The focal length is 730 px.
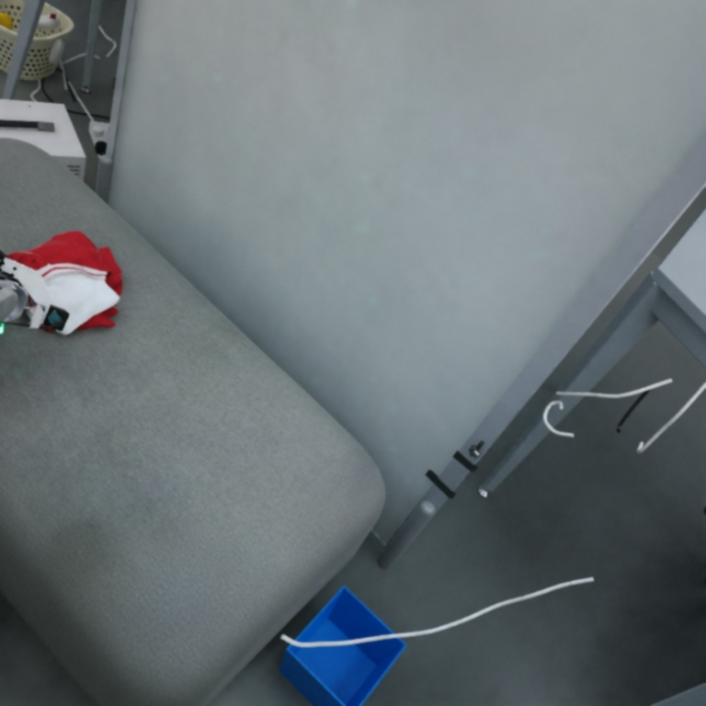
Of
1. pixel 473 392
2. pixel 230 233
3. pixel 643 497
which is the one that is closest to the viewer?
pixel 473 392

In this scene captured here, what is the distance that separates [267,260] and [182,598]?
749 millimetres

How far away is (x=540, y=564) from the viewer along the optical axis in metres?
1.74

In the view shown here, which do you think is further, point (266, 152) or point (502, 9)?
point (266, 152)

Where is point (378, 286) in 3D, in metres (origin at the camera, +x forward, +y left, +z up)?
(1.342, -0.047, 0.123)

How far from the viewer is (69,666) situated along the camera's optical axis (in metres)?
1.08

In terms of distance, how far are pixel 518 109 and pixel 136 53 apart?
3.107ft

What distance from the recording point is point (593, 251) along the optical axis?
103.8cm

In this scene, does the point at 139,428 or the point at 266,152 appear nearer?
the point at 139,428

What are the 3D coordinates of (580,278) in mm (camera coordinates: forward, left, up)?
(1066, -332, 108)

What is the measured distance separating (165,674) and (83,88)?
2008mm

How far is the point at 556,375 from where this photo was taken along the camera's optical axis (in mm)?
2241

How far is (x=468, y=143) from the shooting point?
3.655 ft

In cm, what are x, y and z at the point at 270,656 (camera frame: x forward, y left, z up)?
(137.7, 15.5, -57.4)

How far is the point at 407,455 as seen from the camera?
144.5cm

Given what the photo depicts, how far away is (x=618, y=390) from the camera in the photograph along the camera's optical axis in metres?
2.30

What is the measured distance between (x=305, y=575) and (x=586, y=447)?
1186mm

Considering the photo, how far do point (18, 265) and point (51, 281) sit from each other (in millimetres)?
168

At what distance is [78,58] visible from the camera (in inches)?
98.61

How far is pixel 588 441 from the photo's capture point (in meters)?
2.09

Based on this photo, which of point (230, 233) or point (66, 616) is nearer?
point (66, 616)

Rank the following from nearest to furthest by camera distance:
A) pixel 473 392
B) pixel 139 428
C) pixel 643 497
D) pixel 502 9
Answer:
pixel 502 9
pixel 139 428
pixel 473 392
pixel 643 497

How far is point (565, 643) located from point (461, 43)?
1266 mm
